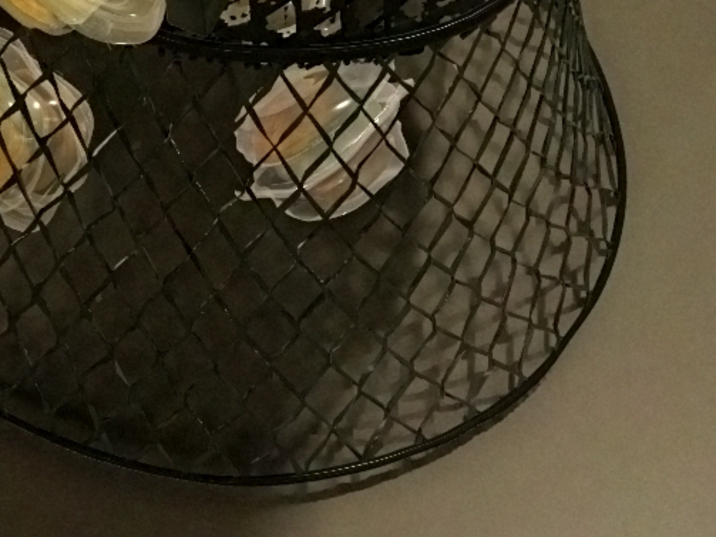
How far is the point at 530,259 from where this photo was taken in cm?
67.4

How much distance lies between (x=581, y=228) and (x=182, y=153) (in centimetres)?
9.3

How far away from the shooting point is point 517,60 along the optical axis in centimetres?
59.7

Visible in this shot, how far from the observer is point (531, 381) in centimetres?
65.2

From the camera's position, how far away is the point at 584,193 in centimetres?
68.4

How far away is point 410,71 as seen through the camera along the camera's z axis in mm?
701

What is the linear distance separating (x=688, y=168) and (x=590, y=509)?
0.305 feet

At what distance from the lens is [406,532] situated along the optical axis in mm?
636

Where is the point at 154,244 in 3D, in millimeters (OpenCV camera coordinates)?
(-46, -5, 673)

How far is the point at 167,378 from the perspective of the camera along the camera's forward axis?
65.4 centimetres

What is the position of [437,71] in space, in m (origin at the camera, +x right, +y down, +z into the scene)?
(0.019, -0.046, 0.701)

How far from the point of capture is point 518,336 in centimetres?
66.3

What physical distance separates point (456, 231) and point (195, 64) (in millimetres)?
75

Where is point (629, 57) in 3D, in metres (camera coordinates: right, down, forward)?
(0.064, -0.050, 0.706)

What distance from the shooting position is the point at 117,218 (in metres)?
0.676

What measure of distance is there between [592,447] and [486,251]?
55 mm
